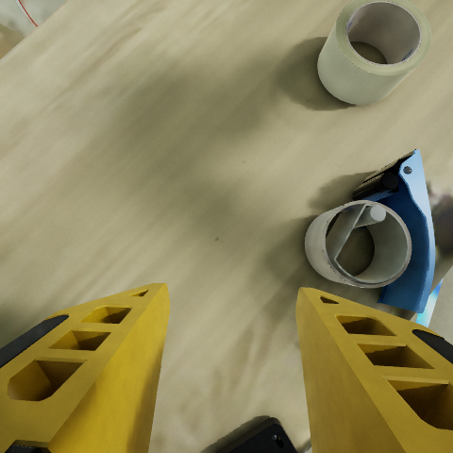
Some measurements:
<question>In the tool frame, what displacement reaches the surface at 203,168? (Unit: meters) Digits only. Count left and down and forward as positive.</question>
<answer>0.037, 0.019, 0.219</answer>
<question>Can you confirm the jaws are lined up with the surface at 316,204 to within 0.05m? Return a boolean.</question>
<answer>False</answer>
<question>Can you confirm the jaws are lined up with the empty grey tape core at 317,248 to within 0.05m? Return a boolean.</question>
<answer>False</answer>
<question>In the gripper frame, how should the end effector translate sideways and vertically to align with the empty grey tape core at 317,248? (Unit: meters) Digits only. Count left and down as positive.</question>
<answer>-0.085, 0.072</answer>
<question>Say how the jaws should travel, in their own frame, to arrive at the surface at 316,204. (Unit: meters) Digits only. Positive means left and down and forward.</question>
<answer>-0.098, 0.052, 0.201</answer>
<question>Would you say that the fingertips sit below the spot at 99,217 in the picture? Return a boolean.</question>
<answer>True</answer>
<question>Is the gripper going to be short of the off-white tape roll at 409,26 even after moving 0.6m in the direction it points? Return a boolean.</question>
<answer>False</answer>
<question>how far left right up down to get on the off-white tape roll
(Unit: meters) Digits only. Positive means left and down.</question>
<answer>-0.187, -0.124</answer>
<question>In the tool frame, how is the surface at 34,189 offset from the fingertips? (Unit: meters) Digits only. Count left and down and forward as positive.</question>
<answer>0.240, 0.040, 0.189</answer>
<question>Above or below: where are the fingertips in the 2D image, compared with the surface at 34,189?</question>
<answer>Below</answer>
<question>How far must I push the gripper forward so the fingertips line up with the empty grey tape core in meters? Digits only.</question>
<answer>0.137</answer>
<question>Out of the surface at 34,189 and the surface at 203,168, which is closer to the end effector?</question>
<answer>surface at 203,168</answer>
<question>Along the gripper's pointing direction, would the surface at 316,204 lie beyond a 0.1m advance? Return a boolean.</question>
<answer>True</answer>
